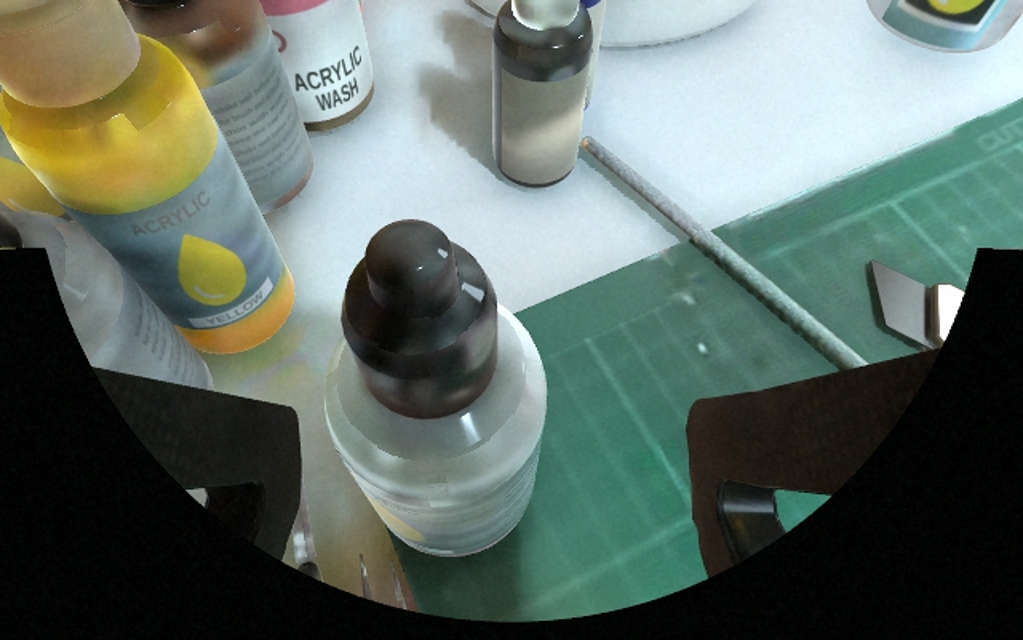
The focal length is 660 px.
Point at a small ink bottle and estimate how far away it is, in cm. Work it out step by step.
Location: (542, 79)
Edge pixels: (492, 94), (586, 94)
Apparent size = 586 - 492 = 94 px
Actual size ≈ 2.4 cm
Depth = focal length · actual size / apparent size = 660 · 2.4 / 94 = 16.9 cm
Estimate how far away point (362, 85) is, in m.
0.20
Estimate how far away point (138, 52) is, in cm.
10.6
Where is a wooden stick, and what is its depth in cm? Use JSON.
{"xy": [708, 240], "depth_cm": 17.7}
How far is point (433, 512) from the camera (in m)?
0.10
